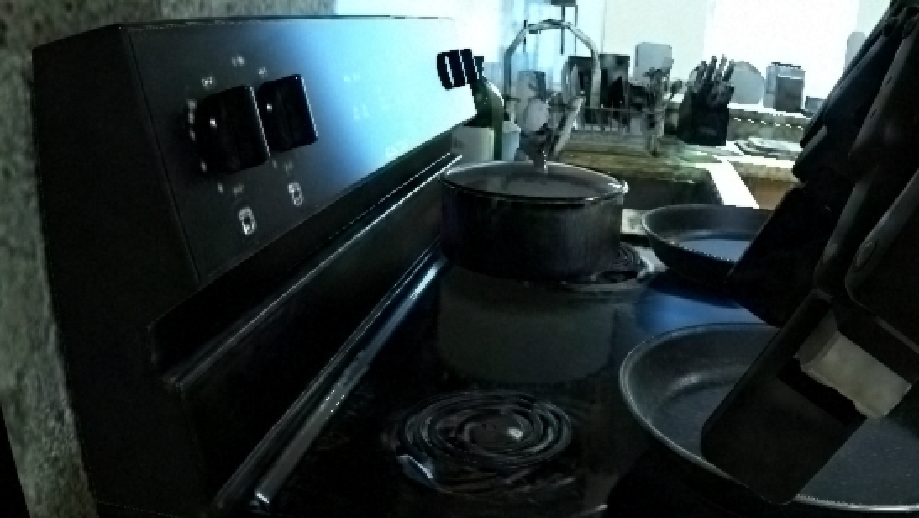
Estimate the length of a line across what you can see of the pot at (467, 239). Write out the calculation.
Physical size ≈ 19.9 cm
Edge pixels: (440, 225), (619, 235)
Size in the image = √((619 - 440)² + (235 - 225)²) = 179 px
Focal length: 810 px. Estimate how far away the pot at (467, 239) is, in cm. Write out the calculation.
Depth = focal length · physical size / size in the image = 810 · 19.9 / 179 = 90.1 cm
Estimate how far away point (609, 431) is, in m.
0.597
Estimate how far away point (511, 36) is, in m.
1.839
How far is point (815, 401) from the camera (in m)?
0.141
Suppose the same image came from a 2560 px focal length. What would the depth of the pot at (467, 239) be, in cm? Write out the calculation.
Depth = focal length · physical size / size in the image = 2560 · 19.9 / 179 = 284.6 cm
